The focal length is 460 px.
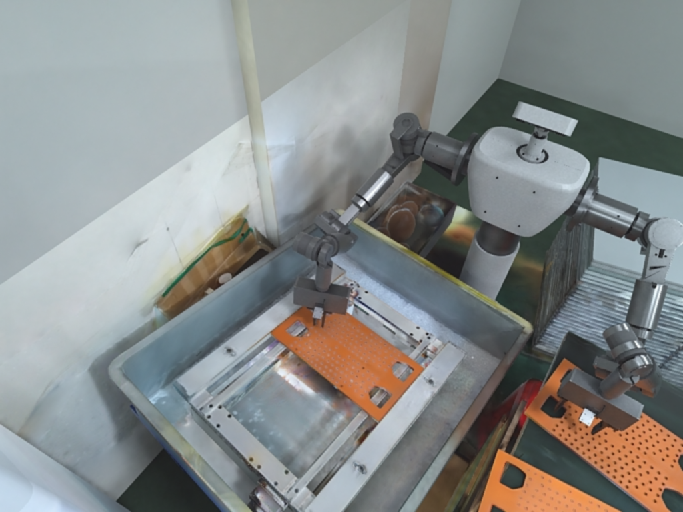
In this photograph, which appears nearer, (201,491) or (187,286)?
(187,286)

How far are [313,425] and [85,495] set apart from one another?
25.20 inches

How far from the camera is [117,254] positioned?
1.290 meters

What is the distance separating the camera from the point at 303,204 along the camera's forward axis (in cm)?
194.4

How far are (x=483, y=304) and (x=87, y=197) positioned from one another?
123.4 centimetres

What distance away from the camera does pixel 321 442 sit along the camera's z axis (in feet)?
4.682

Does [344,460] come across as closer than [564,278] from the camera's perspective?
Yes

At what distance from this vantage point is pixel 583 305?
1879mm

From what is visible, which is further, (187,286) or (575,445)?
(187,286)

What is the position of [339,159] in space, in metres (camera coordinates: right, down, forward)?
(-0.007, -0.430, 2.059)

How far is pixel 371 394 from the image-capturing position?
1.553m

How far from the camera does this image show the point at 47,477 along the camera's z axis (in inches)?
34.26

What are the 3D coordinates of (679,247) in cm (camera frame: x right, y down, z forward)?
(127.4, -3.4, 173.9)

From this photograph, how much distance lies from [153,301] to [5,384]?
1.472ft

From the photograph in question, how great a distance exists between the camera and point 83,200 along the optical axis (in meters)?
1.125

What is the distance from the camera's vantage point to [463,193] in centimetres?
309.6

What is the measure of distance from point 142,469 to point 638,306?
192.5 cm
